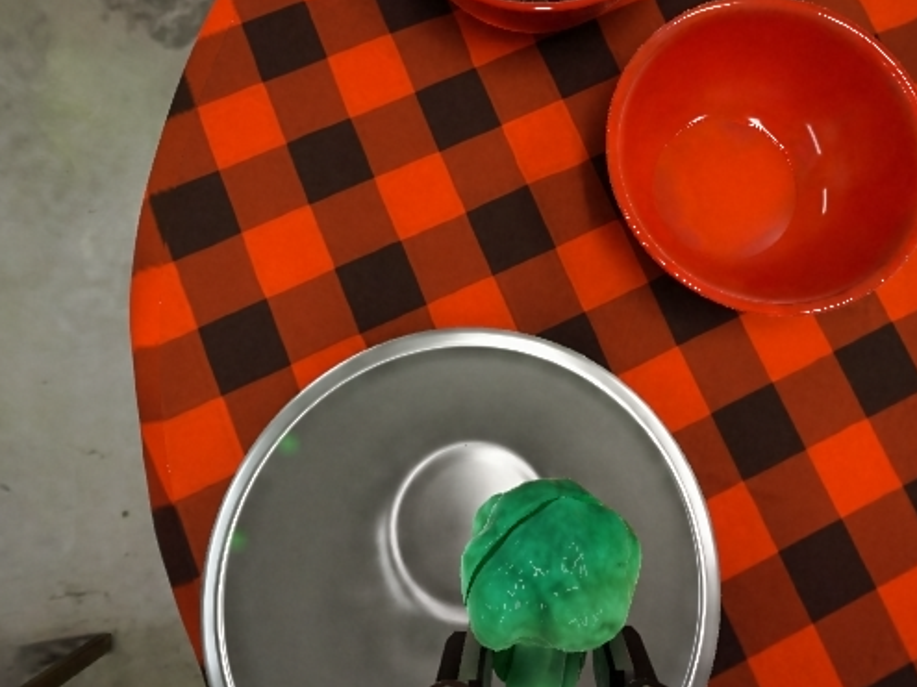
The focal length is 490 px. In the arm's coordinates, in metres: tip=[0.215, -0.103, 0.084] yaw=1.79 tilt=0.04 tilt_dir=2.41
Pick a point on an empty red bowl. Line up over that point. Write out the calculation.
Empty red bowl: at (775, 156)
Going straight down, the gripper lands at: (540, 616)
Offset right in the image ≈ 0.147 m
Offset up in the image ≈ 0.205 m
Image right, in the arm's axes = (cos(yaw), sin(yaw)) = (cos(1.79), sin(1.79)) = (-0.217, 0.976)
Image up, in the arm's axes = (-sin(yaw), cos(yaw)) = (-0.976, -0.217)
Move = offset right × image right + offset up × image up = 0.147 × (-0.217, 0.976) + 0.205 × (-0.976, -0.217) = (-0.232, 0.099) m
Target = tip + move = (0.215, -0.103) + (-0.232, 0.099) = (-0.017, -0.004) m
Distance to move = √((-0.232)² + 0.099²) = 0.252 m
Already lined up (within 0.02 m)? 0.252 ≥ 0.02, so no
